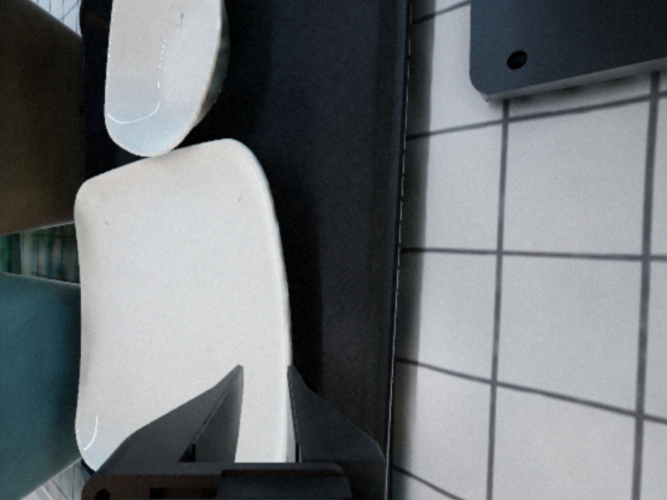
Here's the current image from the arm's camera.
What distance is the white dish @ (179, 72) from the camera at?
Estimated at 10.1 inches.
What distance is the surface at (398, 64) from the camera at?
Estimated at 6.2 inches.
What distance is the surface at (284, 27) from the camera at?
Estimated at 8.1 inches.
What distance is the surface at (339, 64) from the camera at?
Estimated at 7.3 inches.
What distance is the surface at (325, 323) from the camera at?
Estimated at 7.6 inches.
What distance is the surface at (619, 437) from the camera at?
Estimated at 5.2 inches.
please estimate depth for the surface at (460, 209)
Its depth is about 6.2 inches.
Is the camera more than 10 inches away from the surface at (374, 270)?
no
